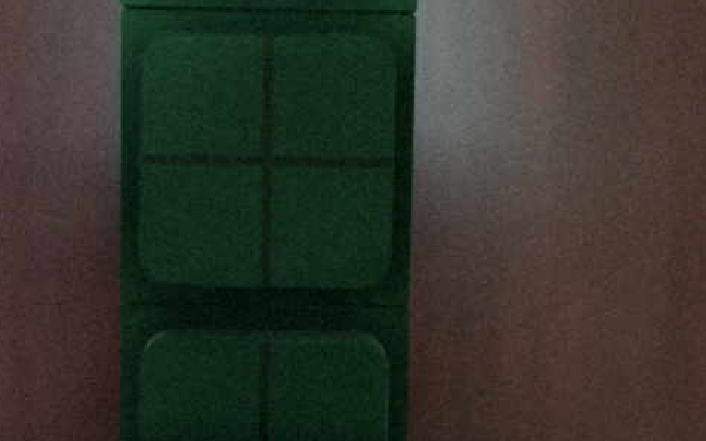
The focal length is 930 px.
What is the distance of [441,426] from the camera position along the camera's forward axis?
0.220 metres

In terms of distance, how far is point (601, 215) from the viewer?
218mm

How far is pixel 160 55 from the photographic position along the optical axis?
93mm

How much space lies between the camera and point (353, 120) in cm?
9.5

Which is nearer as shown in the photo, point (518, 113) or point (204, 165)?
point (204, 165)

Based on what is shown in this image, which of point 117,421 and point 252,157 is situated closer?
point 252,157

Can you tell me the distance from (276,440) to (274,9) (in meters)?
0.045

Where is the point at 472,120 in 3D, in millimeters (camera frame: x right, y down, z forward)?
(27, -23, 214)

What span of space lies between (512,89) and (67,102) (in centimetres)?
10.2

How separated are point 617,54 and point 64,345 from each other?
144mm

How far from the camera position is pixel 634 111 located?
21.7cm

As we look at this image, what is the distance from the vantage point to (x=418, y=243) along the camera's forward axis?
8.50 inches

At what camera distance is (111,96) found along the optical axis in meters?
0.208

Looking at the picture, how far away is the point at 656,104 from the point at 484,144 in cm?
4.1

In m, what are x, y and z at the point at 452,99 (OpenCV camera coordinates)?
(0.023, -0.028, 0.213)

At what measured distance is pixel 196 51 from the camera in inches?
3.65

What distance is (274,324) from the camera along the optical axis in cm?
10.1

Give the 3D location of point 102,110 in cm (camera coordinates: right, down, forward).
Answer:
(-5.7, -2.5, 20.8)

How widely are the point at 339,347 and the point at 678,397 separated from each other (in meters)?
0.151

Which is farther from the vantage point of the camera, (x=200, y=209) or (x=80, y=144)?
(x=80, y=144)

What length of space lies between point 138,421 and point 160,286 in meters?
0.014
